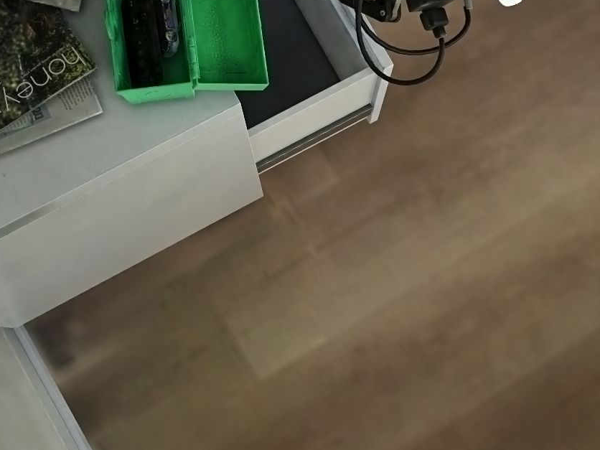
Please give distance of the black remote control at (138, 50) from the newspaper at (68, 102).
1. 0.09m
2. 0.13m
1
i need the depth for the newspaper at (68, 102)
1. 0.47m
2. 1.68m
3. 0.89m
3
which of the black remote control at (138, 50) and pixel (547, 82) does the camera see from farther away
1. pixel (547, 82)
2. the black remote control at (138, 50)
1
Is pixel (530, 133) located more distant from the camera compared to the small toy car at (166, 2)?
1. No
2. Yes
2
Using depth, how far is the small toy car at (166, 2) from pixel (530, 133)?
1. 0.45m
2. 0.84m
2
